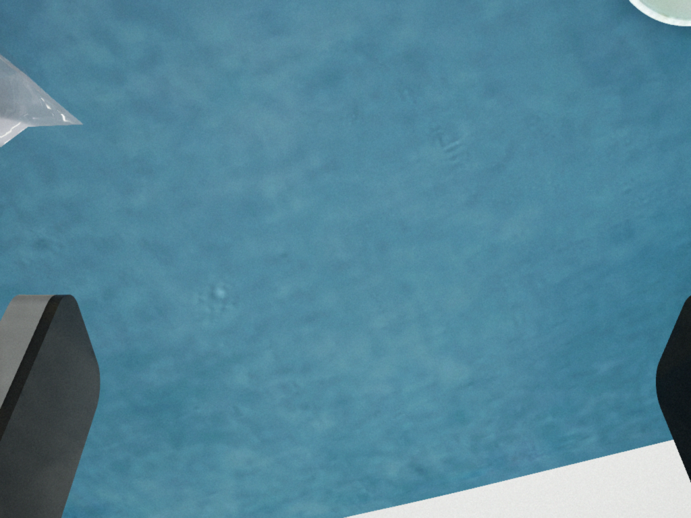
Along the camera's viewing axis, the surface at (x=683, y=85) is 32.4 cm out.
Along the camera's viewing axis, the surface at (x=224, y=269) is 38.7 cm out.
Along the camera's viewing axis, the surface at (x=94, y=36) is 30.3 cm out.
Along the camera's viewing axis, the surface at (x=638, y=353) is 43.8 cm out.
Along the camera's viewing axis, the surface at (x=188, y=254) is 38.0 cm out.
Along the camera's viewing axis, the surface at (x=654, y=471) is 178.4 cm out.
